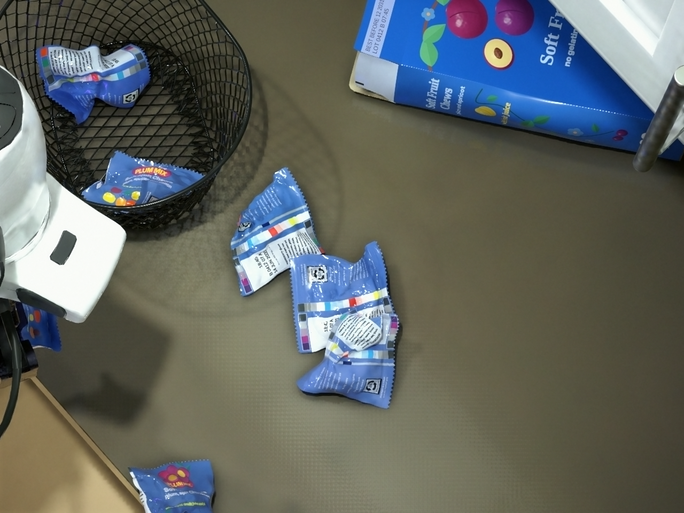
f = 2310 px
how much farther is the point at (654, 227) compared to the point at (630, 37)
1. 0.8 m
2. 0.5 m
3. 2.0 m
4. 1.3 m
2

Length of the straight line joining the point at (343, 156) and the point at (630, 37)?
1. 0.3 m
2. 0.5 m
2

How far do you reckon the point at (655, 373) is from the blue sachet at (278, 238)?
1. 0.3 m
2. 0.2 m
1

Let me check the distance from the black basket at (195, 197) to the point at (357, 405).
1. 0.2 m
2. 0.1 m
1

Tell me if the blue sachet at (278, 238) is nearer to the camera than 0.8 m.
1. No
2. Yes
1

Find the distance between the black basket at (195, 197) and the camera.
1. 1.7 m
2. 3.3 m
1

